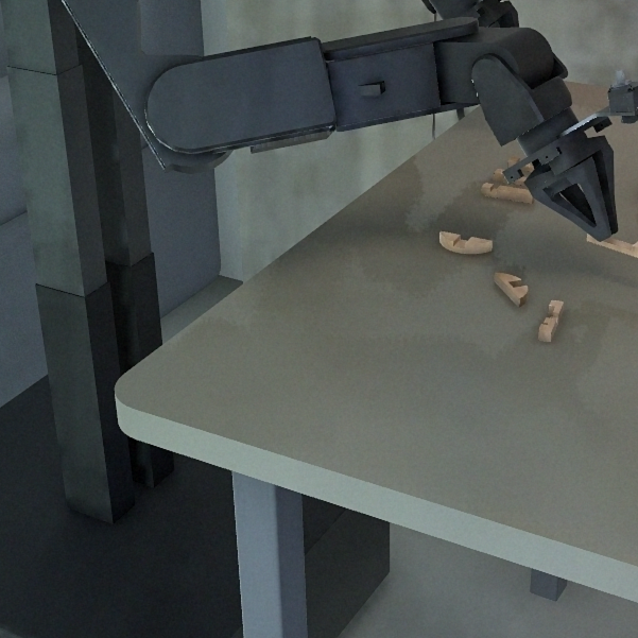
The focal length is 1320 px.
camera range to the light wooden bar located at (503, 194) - 1.40m.
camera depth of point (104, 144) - 1.64m.
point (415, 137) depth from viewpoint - 2.07m.
